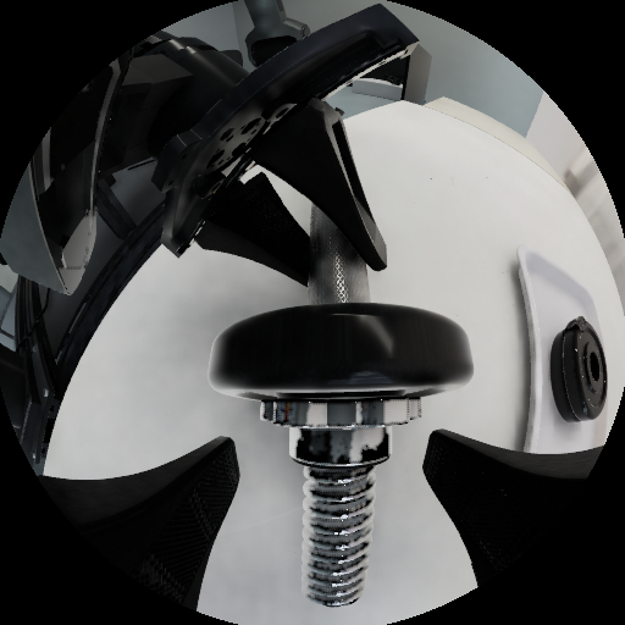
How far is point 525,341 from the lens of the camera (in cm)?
12.7

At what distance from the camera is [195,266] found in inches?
6.65

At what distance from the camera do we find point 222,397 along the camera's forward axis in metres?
0.123

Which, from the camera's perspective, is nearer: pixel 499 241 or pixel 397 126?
pixel 499 241

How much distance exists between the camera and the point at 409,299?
14.8 centimetres

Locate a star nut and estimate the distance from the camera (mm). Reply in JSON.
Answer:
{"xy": [359, 421], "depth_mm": 52}

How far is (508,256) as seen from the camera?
167 mm

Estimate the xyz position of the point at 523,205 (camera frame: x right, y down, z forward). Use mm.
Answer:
(353, -179, 218)

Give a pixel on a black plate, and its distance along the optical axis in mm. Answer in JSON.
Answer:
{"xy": [554, 366], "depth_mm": 103}

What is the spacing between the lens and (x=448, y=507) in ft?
0.149

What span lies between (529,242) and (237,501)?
0.398 meters

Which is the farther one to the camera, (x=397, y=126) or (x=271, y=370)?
(x=397, y=126)

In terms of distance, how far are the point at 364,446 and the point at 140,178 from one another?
0.577 meters

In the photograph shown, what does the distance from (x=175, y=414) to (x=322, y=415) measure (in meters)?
0.122

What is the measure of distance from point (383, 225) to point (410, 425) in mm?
162

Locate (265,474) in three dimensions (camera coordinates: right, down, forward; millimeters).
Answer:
(-27, 94, 103)

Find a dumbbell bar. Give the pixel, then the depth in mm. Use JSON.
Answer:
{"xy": [349, 499], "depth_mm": 53}

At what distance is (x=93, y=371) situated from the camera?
0.420 ft

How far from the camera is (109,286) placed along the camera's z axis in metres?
0.200

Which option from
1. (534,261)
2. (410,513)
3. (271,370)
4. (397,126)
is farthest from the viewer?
(397,126)
